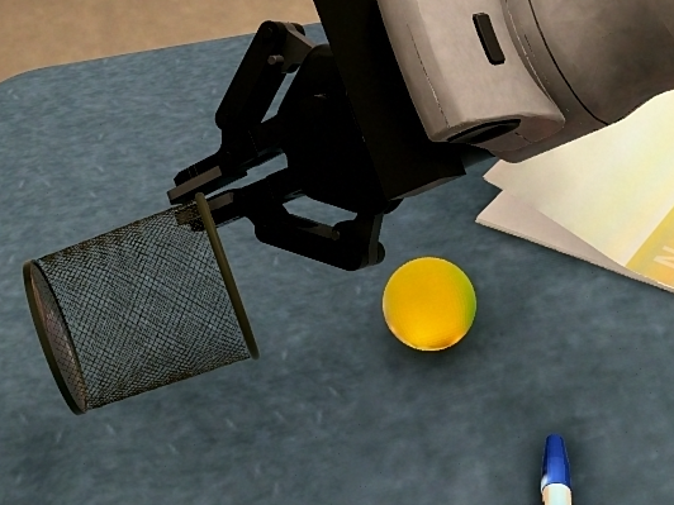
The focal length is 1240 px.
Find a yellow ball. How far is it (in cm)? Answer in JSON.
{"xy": [445, 299], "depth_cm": 66.1}
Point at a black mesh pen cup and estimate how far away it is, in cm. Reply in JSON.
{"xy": [67, 377], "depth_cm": 60.1}
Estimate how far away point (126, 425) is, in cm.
66.2
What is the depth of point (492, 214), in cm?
78.4
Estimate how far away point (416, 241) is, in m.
0.77
